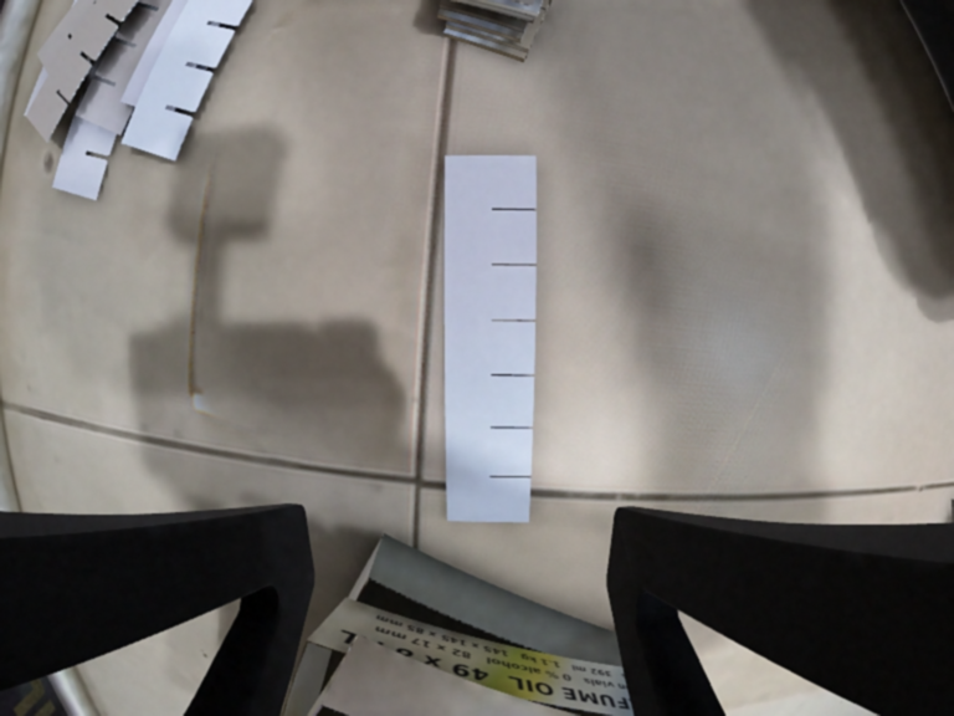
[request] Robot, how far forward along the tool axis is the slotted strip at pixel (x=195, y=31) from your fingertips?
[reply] About 106 millimetres
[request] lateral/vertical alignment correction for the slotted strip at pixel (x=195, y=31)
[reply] 117 millimetres to the left, 153 millimetres up
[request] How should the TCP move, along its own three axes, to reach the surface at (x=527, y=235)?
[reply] 21 millimetres to the right, 57 millimetres up, 113 millimetres forward
